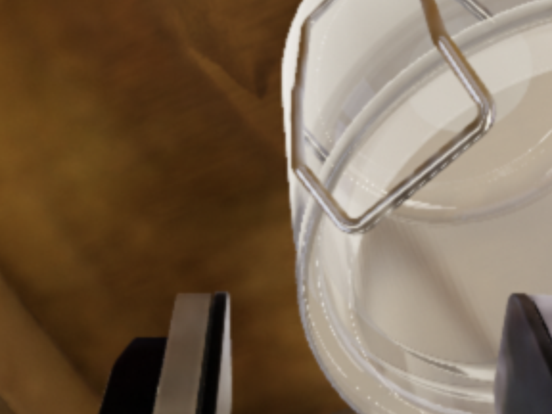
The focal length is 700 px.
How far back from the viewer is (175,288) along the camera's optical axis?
22.4cm

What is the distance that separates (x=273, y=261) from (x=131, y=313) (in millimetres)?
49

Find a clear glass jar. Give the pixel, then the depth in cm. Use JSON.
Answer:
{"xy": [528, 146], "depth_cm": 19.1}

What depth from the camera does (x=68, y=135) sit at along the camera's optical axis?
19.3 cm

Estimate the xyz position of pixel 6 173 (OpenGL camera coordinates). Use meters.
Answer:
(-0.076, 0.010, -0.199)

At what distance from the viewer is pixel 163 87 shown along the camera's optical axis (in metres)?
0.18

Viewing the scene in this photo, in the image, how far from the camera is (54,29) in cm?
17.5

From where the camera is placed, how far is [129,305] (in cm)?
22.7

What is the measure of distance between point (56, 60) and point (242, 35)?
49 mm

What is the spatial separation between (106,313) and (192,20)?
0.10m

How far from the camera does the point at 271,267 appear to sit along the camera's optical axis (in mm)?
220

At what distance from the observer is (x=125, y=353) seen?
91mm

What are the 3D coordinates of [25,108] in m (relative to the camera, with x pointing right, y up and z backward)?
(-0.068, 0.027, -0.188)

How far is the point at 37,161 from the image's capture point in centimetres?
19.7

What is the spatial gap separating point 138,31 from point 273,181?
5.7cm
